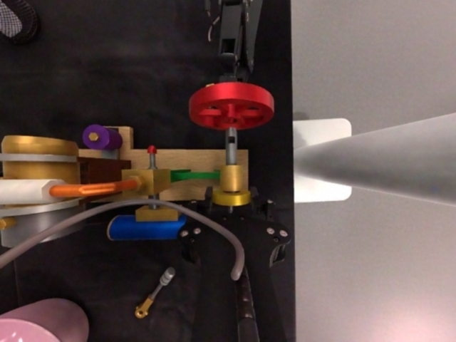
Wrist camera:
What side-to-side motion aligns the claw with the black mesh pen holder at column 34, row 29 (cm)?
34.3 left

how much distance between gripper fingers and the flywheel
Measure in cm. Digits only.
10.4

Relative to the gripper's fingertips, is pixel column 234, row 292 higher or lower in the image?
lower

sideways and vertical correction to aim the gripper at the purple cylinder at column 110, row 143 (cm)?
19.6 left and 4.7 up

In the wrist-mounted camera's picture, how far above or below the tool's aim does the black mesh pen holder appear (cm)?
22.0 up

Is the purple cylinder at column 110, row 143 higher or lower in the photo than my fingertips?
higher

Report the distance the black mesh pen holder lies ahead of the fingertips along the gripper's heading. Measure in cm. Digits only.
18.1

